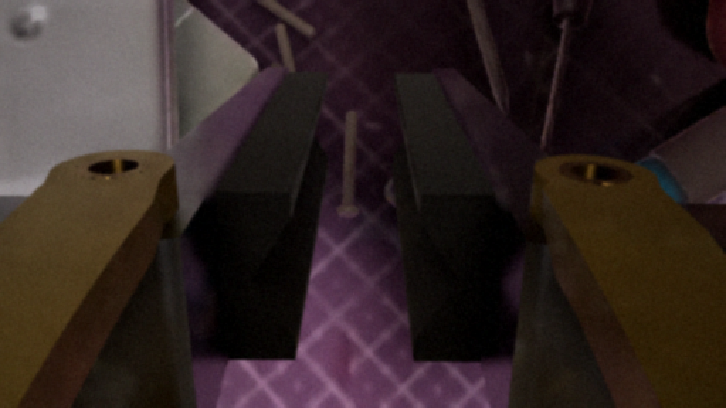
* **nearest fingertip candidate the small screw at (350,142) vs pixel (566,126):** the small screw at (350,142)
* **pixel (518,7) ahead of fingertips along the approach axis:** 3.4 centimetres
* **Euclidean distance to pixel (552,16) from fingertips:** 5.8 centimetres
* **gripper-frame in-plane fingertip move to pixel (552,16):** right by 4.5 centimetres; up by 1.8 centimetres
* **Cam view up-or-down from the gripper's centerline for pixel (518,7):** up
